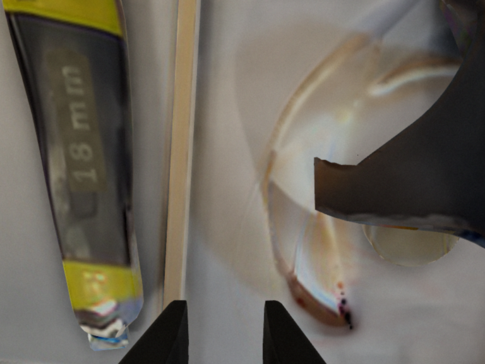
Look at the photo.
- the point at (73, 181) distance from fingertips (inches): 4.0
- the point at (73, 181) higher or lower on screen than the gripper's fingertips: higher
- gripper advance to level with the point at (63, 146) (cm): 8.9
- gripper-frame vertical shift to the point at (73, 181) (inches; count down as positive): 0.4
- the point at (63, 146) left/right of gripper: left
